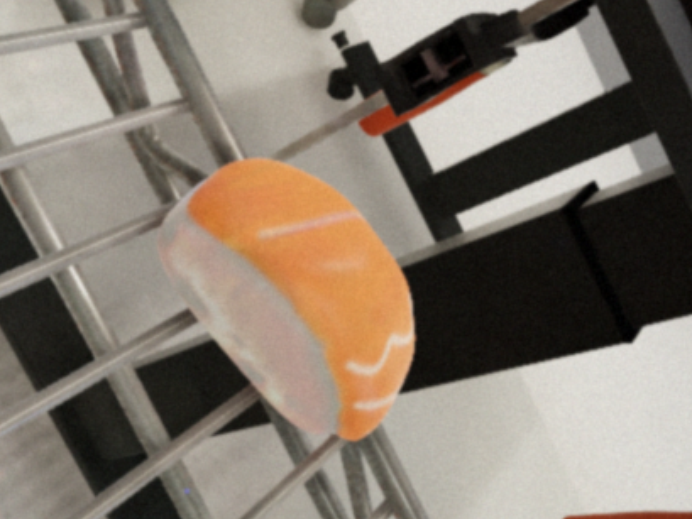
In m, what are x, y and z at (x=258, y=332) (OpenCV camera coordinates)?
(-0.016, 0.014, 0.143)

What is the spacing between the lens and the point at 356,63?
1.36m

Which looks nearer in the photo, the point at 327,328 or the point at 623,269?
the point at 327,328

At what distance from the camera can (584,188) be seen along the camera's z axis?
1.465 ft

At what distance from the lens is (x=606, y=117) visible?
118.6 centimetres

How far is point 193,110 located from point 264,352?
5.6 cm

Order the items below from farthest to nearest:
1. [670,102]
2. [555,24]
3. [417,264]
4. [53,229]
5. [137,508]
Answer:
1. [137,508]
2. [417,264]
3. [555,24]
4. [670,102]
5. [53,229]

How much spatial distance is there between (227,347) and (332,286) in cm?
2.7

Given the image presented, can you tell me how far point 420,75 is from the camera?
0.32 metres

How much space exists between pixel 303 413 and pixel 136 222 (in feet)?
0.16

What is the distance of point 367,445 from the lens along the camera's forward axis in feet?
0.57

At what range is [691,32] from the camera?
0.32m

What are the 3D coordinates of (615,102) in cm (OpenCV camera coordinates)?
(38.4, -22.6, 117.2)

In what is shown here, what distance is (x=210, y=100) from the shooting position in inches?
6.54

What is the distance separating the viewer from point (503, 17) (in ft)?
0.97

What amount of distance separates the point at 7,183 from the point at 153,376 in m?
0.58

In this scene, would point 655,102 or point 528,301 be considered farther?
point 528,301

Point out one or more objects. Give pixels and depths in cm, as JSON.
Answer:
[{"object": "orange sushi toy", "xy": [291, 305], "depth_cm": 13.6}]
